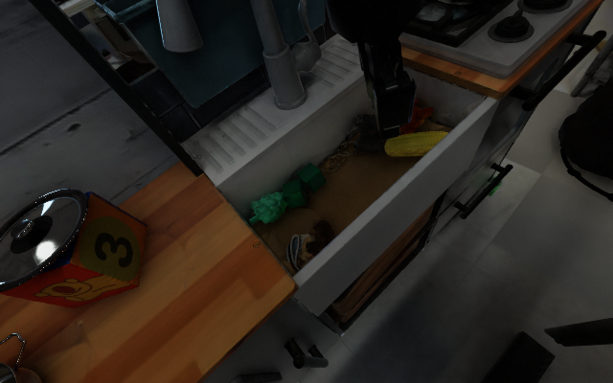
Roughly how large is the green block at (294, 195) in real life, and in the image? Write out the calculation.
Physical size ~ 3.9 cm
Edge pixels: (291, 182), (298, 206)
Size in pixels = sqrt((298 - 291)**2 + (206 - 182)**2) = 25 px
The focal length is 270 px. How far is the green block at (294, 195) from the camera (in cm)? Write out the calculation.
Depth = focal length * physical size / size in pixels = 270 * 3.9 / 25 = 42.1 cm
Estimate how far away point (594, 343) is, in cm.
20.7
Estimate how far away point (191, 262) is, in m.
0.281
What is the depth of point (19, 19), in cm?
21.3
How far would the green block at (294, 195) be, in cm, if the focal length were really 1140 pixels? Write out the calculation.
Depth = focal length * physical size / size in pixels = 1140 * 3.9 / 25 = 177.8 cm
